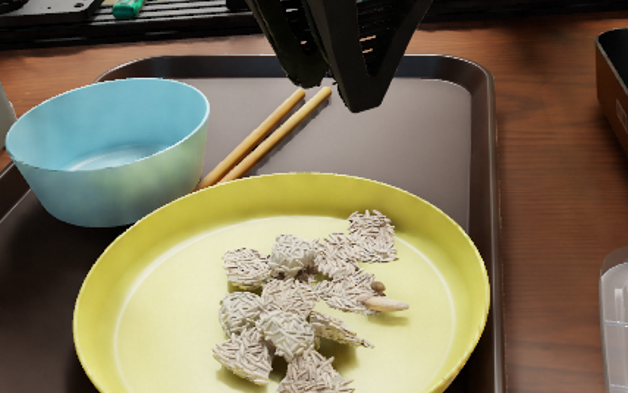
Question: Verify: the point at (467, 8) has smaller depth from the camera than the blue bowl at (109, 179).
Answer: no

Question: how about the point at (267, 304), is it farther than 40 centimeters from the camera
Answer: no

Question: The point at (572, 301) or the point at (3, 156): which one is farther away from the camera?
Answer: the point at (3, 156)

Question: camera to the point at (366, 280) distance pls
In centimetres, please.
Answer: 36.1 centimeters

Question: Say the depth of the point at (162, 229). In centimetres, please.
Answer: 39.9 centimeters

